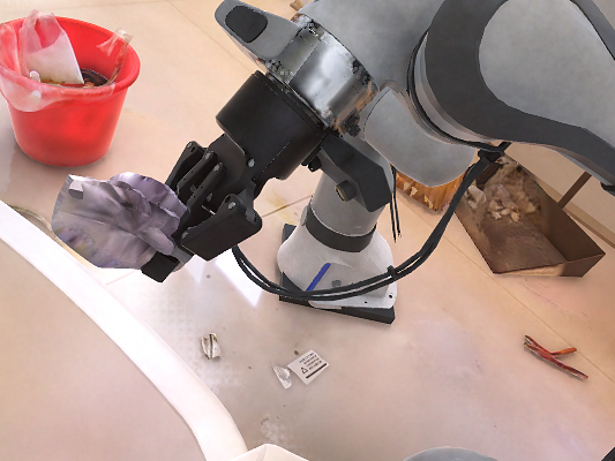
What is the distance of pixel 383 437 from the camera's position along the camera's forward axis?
801 mm

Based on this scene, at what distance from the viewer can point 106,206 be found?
0.393 meters

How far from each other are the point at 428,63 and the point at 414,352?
2.255 feet

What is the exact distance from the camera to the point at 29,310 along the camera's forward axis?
7.53 inches

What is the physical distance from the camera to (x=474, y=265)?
45.31 inches

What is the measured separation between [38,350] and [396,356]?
0.781 meters

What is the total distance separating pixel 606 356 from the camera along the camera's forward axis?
108.4cm

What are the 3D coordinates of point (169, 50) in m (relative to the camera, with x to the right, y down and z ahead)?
(-0.348, -0.454, 1.367)

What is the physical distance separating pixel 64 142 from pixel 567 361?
98.5cm

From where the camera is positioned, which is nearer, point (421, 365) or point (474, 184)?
point (421, 365)

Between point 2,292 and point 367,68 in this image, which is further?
point 367,68

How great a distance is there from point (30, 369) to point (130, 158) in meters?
0.904

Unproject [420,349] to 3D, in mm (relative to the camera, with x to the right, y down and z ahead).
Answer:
(192, 203, 942)

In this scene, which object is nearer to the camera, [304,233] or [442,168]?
[442,168]

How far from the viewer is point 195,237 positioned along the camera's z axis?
1.292 ft

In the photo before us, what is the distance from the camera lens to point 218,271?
3.010ft

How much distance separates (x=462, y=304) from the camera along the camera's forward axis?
1.055m
